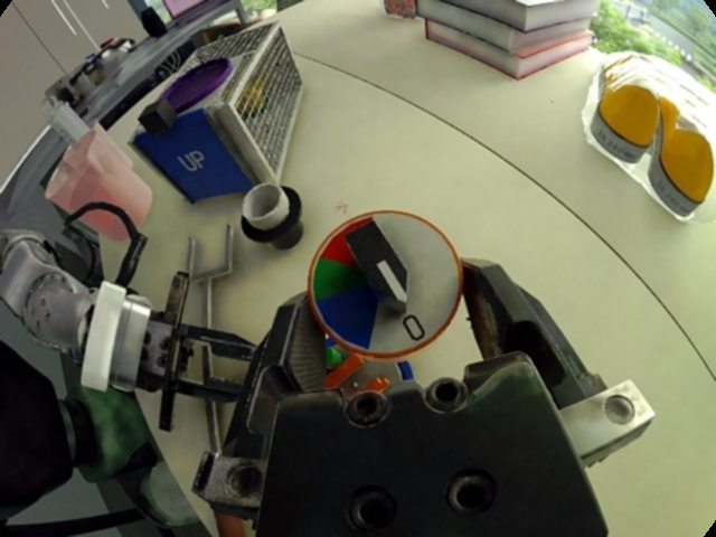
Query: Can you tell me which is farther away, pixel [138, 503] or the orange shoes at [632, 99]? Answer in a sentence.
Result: Pixel [138, 503] is the more distant one.
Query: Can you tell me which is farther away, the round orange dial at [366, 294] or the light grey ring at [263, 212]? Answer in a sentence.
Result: The light grey ring is the more distant one.
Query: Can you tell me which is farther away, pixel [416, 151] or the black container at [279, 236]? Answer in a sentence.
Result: Pixel [416, 151] is the more distant one.
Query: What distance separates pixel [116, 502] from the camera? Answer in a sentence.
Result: That's 81.2 cm.
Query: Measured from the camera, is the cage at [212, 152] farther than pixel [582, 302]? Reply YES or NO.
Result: YES
